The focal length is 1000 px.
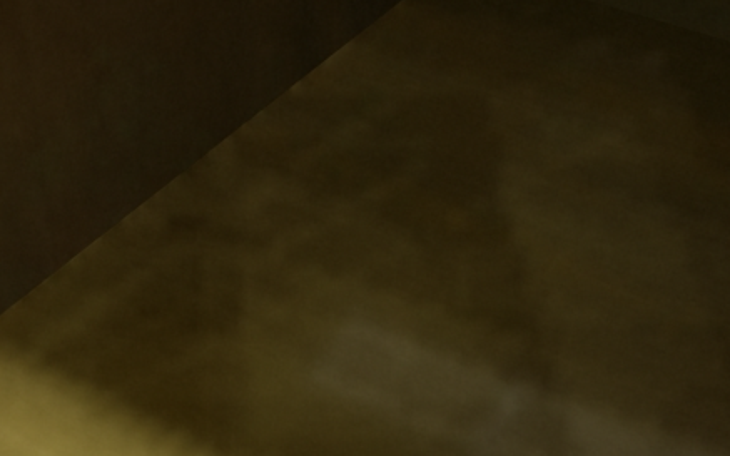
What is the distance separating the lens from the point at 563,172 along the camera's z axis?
322mm

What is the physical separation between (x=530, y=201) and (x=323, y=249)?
0.069 metres

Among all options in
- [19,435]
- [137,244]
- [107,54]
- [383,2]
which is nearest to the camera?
[19,435]

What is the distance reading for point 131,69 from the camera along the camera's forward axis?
0.266 m

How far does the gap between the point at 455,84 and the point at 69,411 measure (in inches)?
7.44

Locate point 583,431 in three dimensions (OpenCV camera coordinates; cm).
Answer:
(5.2, 4.8, 23.9)

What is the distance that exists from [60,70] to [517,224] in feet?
0.450

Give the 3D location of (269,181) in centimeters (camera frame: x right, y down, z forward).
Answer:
(-2.9, -1.4, 30.6)

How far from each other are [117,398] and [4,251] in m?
0.048

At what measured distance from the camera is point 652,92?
14.37 inches

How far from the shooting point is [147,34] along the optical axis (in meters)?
0.267

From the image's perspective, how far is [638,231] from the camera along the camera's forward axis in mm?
301

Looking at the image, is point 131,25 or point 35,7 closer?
point 35,7

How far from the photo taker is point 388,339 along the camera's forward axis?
0.844 feet

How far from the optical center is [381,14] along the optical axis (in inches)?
15.67

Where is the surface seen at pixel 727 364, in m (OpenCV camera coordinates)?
(0.093, 0.035, 0.260)

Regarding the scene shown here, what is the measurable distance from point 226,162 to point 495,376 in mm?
113

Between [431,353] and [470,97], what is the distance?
0.127m

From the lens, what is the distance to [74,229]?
0.269m

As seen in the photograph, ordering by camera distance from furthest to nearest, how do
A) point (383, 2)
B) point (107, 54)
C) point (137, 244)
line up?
1. point (383, 2)
2. point (137, 244)
3. point (107, 54)

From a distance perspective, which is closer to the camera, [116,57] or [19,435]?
[19,435]

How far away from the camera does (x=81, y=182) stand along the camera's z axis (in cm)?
26.4

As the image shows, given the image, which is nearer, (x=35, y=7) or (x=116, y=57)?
(x=35, y=7)
